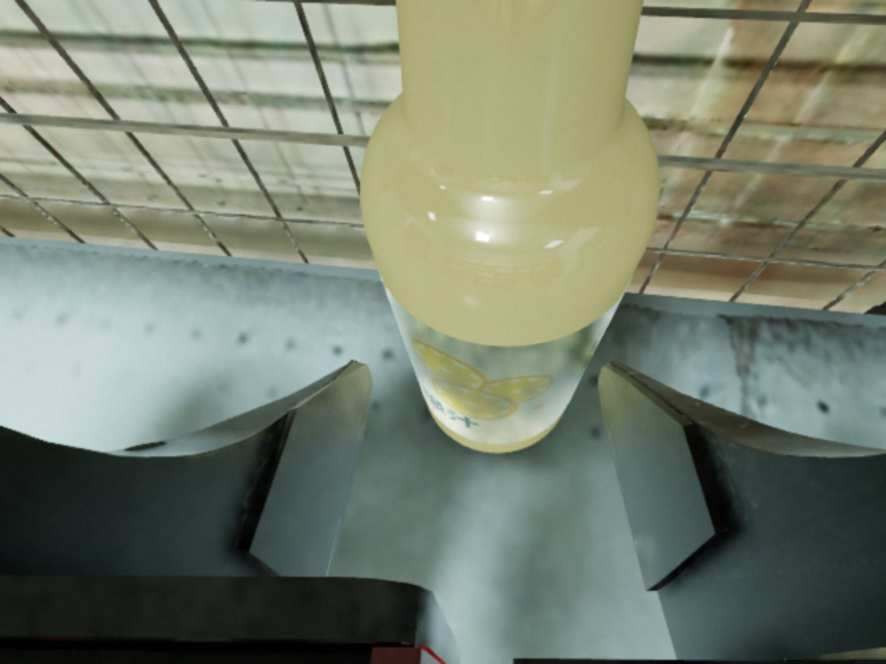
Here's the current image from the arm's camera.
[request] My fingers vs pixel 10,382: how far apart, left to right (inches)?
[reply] 8.9 inches to the left.
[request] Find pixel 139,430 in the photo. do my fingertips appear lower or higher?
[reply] Higher.
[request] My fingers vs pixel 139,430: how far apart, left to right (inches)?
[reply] 6.1 inches to the left.
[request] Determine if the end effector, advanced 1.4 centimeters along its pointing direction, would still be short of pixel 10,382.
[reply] Yes.
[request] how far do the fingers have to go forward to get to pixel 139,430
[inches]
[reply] 0.3 inches.
